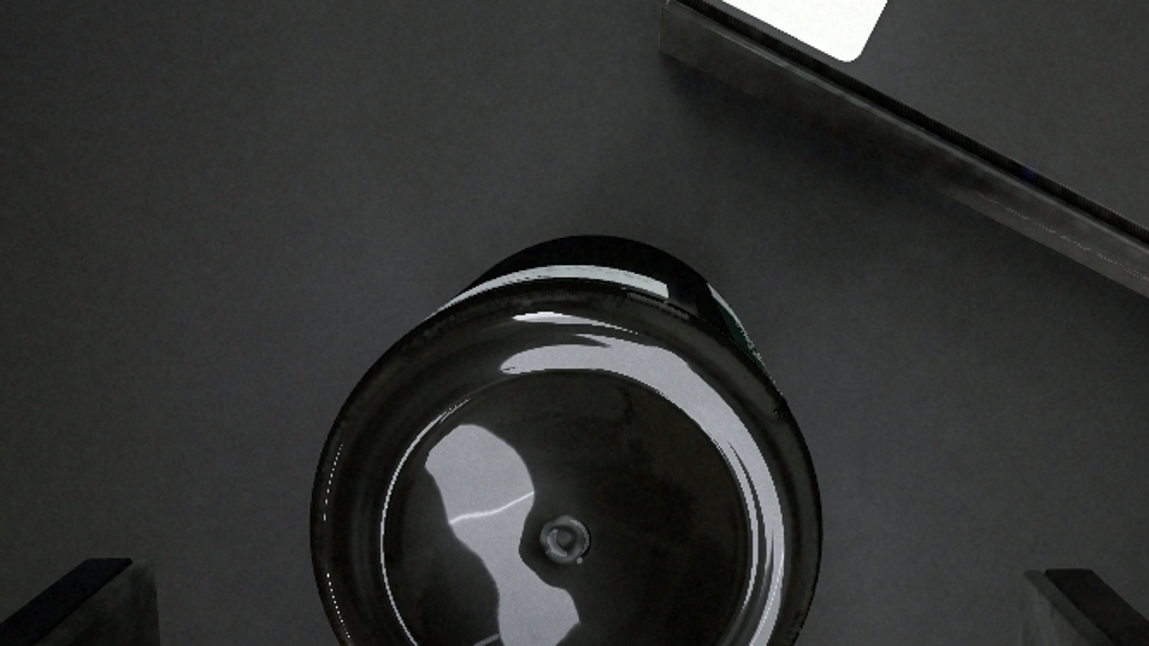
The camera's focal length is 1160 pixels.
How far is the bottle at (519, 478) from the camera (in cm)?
13.9
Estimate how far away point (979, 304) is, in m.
0.252
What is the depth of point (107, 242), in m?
0.250
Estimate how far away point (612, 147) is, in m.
0.246
